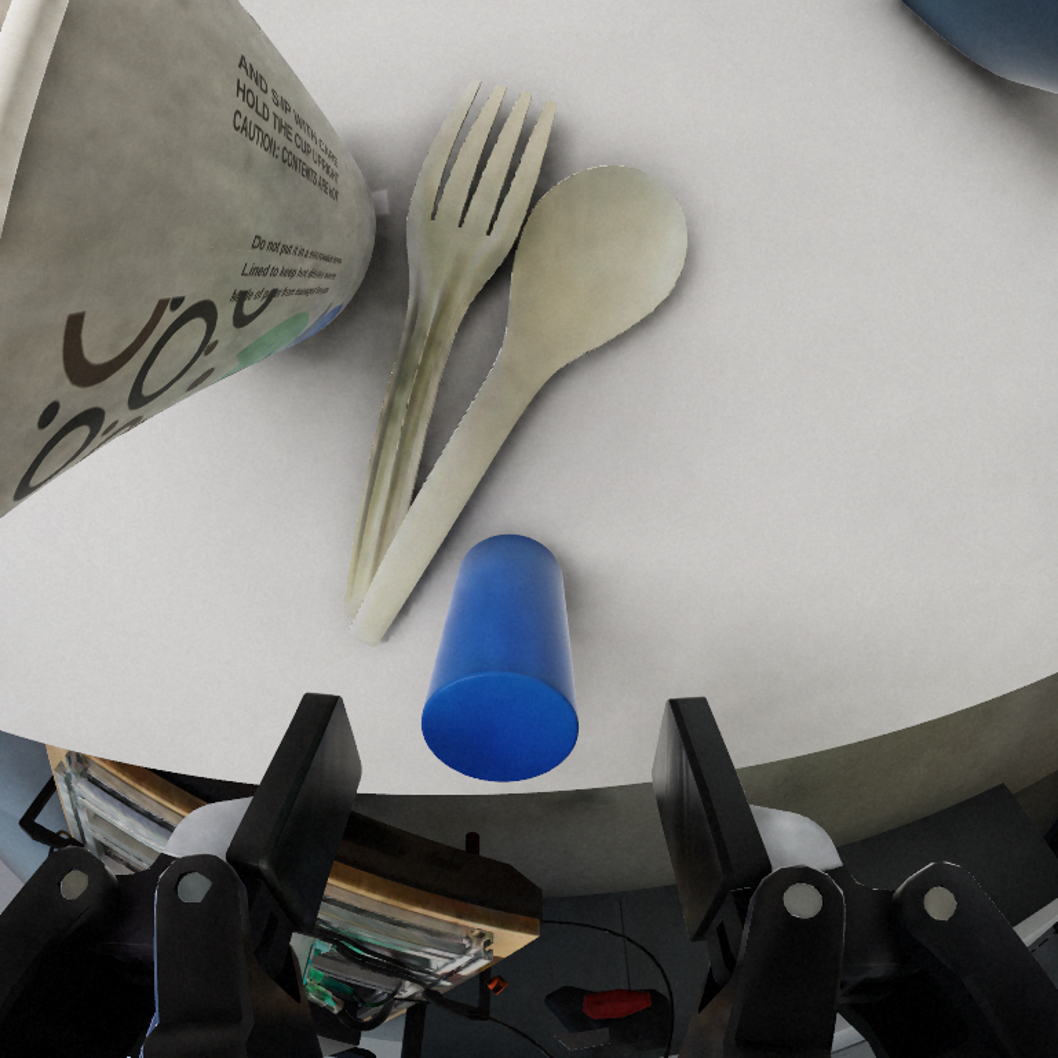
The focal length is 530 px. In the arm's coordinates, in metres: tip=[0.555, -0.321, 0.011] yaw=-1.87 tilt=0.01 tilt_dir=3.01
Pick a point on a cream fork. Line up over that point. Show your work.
Cream fork: pixel (444, 284)
Spot straight below the gripper: (511, 578)
Gap right in the picture ≈ -0.014 m
Gap up in the picture ≈ 0.079 m
Picture right, in the arm's axes = (cos(yaw), sin(yaw)) = (cos(-1.87), sin(-1.87)) = (-0.295, -0.956)
Picture up, in the arm's axes = (-sin(yaw), cos(yaw)) = (0.956, -0.295)
Move = gap right · picture right + gap up · picture up = -0.014 · (-0.295, -0.956) + 0.079 · (0.956, -0.295) = (0.080, -0.010) m
Goal = tip + move = (0.555, -0.321) + (0.080, -0.010) = (0.635, -0.331) m
Length of the move = √(0.080² + (-0.010)²) = 0.081 m
Already lined up (within 0.02 m)? 0.081 ≥ 0.02, so no
